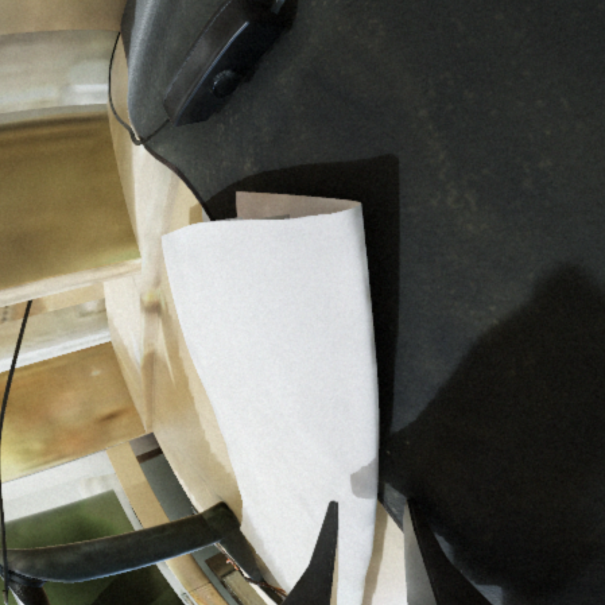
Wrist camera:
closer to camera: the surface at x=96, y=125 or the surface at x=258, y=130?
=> The surface at x=258, y=130
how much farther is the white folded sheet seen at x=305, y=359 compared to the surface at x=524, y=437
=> 3.3 cm
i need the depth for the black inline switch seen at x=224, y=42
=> 7.6 cm
